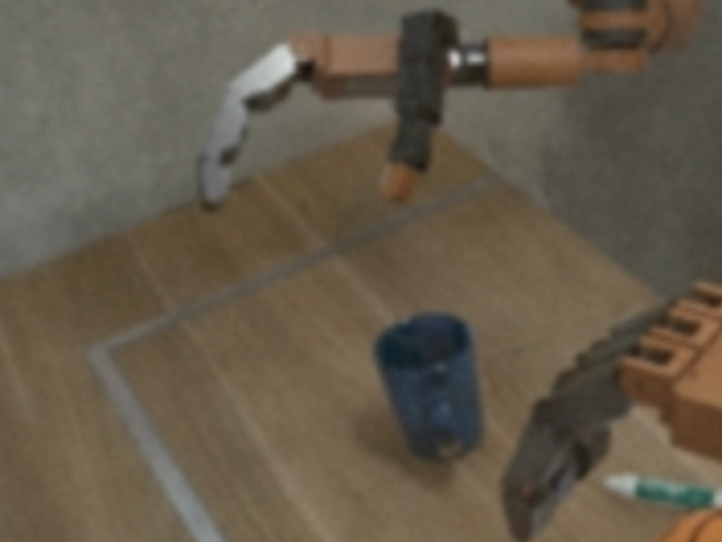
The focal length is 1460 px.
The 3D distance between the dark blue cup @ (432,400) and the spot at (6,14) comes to 0.70m.
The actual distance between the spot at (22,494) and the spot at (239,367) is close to 0.23m.
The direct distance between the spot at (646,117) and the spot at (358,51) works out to 0.73m.
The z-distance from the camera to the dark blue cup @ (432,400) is 1.16m.
